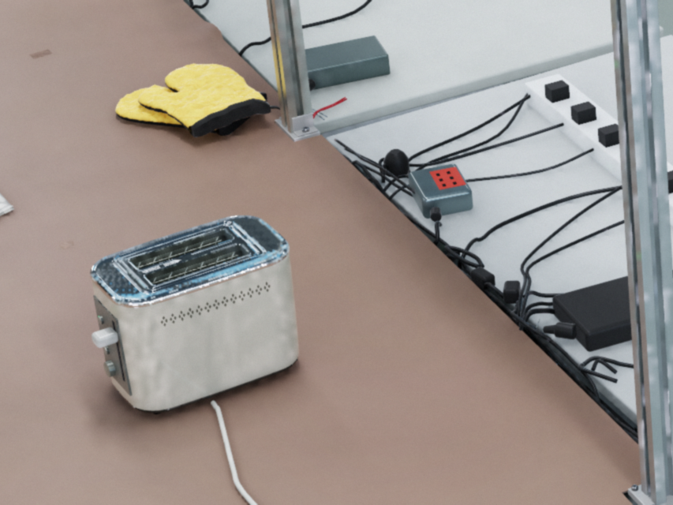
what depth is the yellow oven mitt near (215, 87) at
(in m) The distance from the camera to the yellow oven mitt near (215, 87) is 4.45 m.
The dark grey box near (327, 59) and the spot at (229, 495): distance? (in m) The real-world distance between the dark grey box near (327, 59) and the spot at (229, 495) is approximately 1.20 m.
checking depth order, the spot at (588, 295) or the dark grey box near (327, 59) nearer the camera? In this photo, of the spot at (588, 295) and the dark grey box near (327, 59), the one closer to the camera is the spot at (588, 295).
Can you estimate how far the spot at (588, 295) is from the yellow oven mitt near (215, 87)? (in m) Measured point to point, the yellow oven mitt near (215, 87) and the spot at (588, 295) are 0.91 m apart.
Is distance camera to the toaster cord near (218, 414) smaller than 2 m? no
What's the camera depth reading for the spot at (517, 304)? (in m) From the viewpoint of this photo, the spot at (517, 304) is 3.82 m away.
